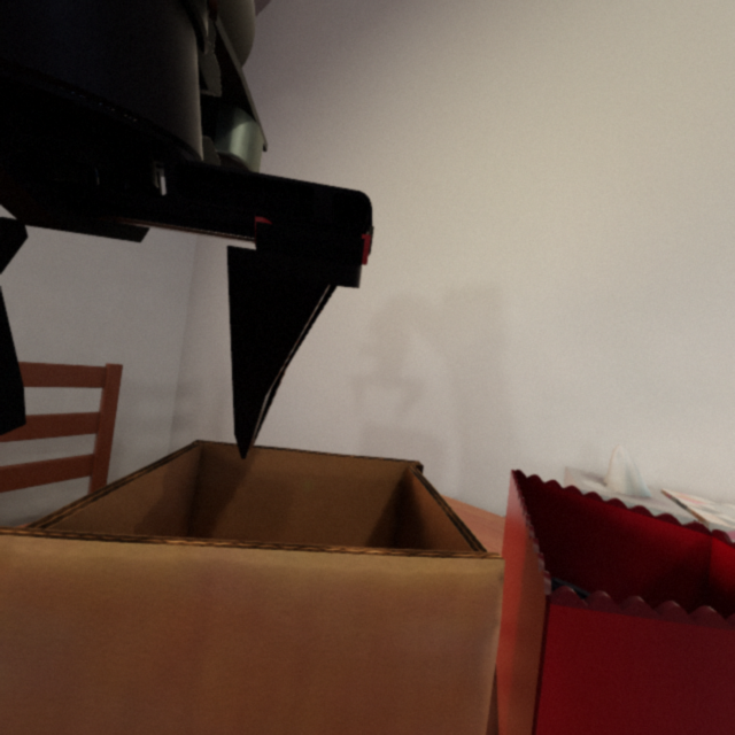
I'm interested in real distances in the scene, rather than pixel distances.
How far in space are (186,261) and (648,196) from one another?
1.616 meters

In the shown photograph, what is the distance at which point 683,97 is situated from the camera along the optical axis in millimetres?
414

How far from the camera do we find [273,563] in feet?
0.263

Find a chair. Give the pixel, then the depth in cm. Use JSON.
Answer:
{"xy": [43, 372], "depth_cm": 64.7}

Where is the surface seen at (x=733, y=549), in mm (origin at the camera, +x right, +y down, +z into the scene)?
(243, 121, 173)

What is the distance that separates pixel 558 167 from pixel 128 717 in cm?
77.4

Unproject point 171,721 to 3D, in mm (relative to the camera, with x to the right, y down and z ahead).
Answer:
(-57, 103, 76)

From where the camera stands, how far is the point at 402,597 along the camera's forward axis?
8.4cm

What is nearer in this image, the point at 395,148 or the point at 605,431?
the point at 605,431

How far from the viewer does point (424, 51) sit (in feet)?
2.228

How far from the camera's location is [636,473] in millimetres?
334

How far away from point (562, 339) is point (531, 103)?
1.609ft

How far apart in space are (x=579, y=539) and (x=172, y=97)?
363 millimetres

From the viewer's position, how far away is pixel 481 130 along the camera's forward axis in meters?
0.582

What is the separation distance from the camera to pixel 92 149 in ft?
0.222

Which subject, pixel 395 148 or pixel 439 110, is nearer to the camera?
pixel 439 110

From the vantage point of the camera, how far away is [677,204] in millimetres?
408

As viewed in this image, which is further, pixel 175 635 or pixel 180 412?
pixel 180 412
